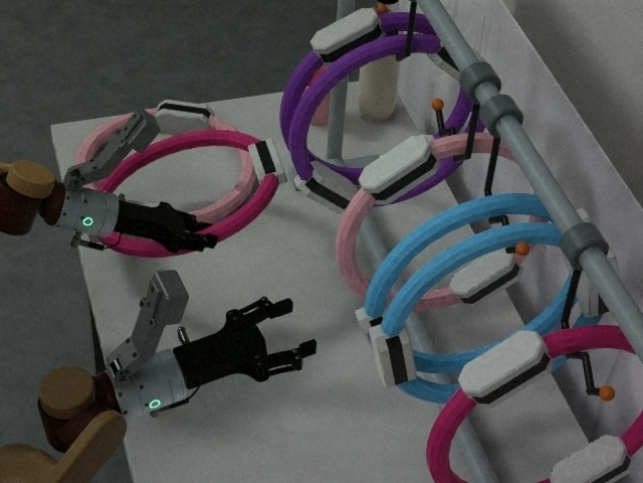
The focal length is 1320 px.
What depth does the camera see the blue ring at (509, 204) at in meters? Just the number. 1.45
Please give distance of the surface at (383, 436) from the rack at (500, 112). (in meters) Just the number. 0.52
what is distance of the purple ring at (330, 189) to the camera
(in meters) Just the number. 1.78
